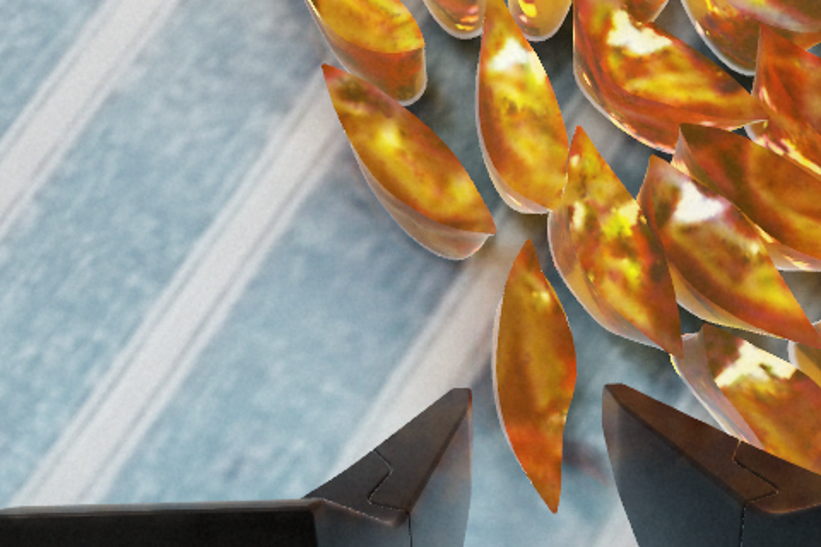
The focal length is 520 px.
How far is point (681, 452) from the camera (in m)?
0.071
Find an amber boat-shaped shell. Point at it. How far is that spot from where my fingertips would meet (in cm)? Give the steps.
Where the fingertips would meet: pixel (537, 411), depth ≈ 11.0 cm
Amber boat-shaped shell: pixel (529, 414), depth ≈ 12.9 cm
Forward = object depth − fingertip depth = 12.9 − 11.0 = 1.9 cm
Right of the fingertips ≈ 0.0 cm
Down from the fingertips ≈ 0.6 cm
Straight-line distance = √(forward² + right² + down²) = √(1.9² + 0.0² + 0.6²) = 2.0 cm
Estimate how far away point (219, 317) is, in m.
0.160
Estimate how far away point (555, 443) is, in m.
0.127
